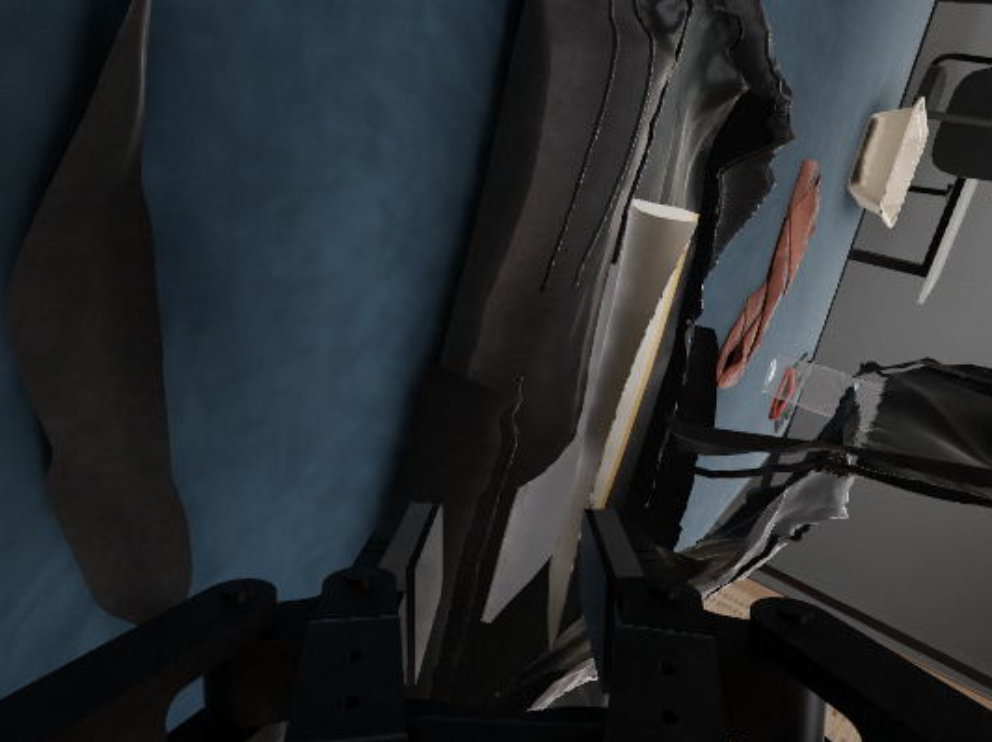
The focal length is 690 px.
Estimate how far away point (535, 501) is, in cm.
32.4
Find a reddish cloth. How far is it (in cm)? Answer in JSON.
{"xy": [758, 307], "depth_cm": 64.1}
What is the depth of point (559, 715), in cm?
8.3
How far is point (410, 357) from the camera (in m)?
0.252
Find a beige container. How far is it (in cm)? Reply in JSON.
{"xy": [896, 157], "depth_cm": 75.0}
